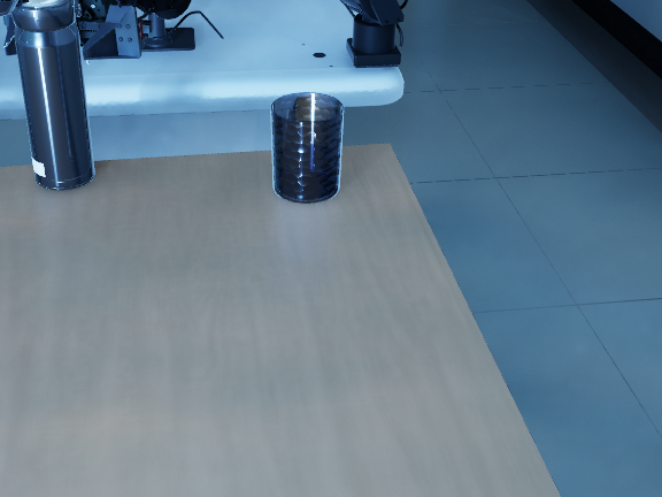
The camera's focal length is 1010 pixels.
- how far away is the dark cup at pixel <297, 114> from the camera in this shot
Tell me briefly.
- Somewhere near 43.7 inches.
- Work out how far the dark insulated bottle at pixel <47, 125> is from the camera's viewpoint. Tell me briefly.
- 41.8 inches.
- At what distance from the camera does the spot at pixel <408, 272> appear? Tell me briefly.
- It's roughly 38.6 inches from the lens.
